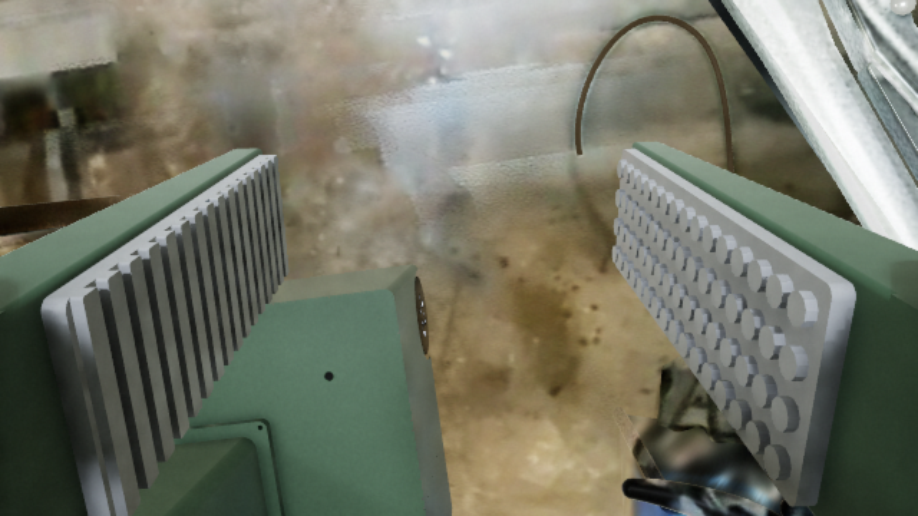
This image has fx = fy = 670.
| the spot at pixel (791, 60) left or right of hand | right |
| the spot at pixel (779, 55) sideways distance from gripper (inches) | right 3.3 |
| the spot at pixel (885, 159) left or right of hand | right |
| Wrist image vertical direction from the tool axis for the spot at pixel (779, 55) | up |
